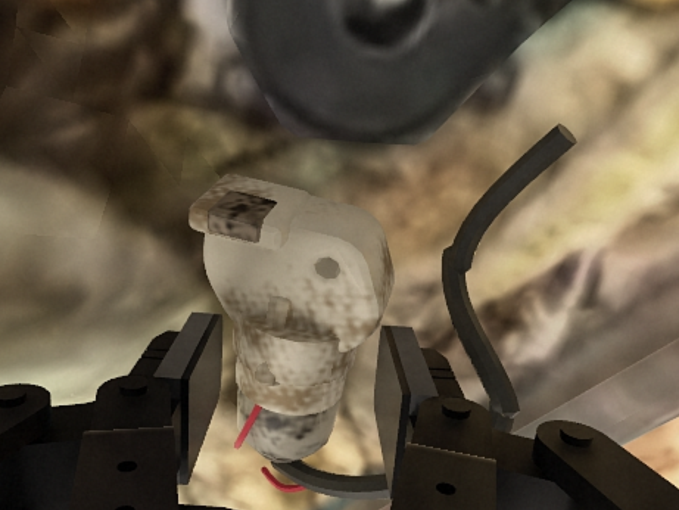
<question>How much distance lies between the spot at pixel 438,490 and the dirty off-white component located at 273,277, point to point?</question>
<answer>~0.076 m</answer>
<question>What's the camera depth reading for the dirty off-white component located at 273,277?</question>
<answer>~0.150 m</answer>
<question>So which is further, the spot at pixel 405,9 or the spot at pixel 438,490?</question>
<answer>the spot at pixel 405,9</answer>
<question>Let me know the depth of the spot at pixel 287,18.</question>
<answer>~0.122 m</answer>
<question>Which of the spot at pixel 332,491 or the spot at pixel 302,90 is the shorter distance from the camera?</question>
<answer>the spot at pixel 302,90</answer>
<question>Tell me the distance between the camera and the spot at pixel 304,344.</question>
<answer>~0.150 m</answer>
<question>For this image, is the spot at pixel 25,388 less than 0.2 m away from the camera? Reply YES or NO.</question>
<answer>YES</answer>
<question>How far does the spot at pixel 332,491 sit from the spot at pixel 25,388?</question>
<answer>~0.087 m</answer>
